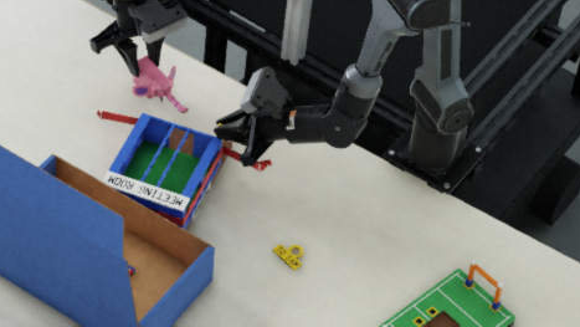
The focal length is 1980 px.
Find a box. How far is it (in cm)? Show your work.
Location: (25, 240)
Edges: (39, 300), (106, 184)
Size in pixels = √((106 - 39)² + (300 - 184)²) = 134 px
True size ≈ 20.4 cm
Depth = focal length × true size / size in pixels = 1980 × 20.4 / 134 = 301.4 cm
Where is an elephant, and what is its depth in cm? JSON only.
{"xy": [148, 82], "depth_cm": 318.3}
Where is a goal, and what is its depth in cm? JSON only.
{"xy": [473, 267], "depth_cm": 293.7}
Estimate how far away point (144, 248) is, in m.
3.02
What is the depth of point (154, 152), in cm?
313.7
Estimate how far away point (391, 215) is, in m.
3.09
